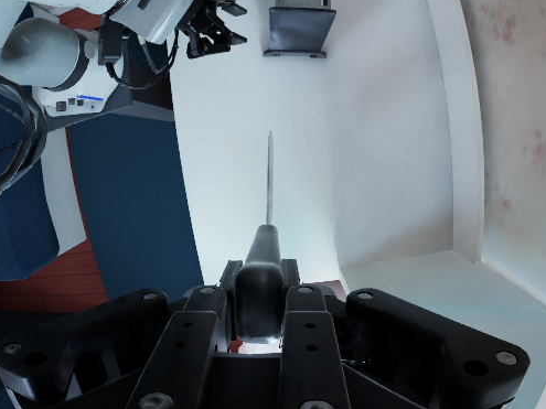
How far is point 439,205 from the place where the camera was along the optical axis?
23.80 inches

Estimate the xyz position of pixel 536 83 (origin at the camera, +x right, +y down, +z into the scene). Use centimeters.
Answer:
(40.5, -19.4, 33.1)

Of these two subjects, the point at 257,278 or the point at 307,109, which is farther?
the point at 307,109

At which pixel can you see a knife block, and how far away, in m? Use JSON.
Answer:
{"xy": [304, 23], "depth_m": 0.392}

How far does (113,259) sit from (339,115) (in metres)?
1.364

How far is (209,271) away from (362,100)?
47.1 centimetres

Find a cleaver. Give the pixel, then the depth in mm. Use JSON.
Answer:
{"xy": [249, 290], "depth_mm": 105}

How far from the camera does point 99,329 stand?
0.233ft

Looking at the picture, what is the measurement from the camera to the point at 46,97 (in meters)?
0.471

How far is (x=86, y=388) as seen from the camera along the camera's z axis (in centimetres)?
6.6

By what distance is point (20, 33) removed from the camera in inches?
11.69

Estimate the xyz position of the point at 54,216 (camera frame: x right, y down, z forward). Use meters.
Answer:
(-1.007, 0.046, 1.184)

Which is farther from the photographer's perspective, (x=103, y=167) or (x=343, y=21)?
(x=103, y=167)

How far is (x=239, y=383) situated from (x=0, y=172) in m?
1.301

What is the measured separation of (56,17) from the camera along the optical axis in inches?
45.76

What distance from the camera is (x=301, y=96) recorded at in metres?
0.568

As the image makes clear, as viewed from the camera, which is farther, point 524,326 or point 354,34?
point 354,34

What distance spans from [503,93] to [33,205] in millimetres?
1547

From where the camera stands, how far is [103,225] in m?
1.402
